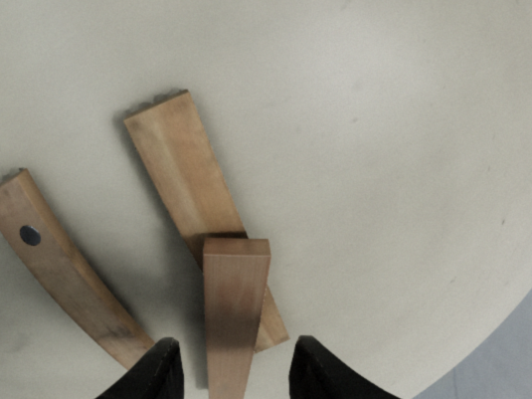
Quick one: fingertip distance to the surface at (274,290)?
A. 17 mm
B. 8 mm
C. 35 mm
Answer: C
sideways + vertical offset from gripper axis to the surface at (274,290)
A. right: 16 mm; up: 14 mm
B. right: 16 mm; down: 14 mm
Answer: A
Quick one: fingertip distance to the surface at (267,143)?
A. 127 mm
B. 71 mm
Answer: B
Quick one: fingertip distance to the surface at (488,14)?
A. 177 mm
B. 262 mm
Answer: A
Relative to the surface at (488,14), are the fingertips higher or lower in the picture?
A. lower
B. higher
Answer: A
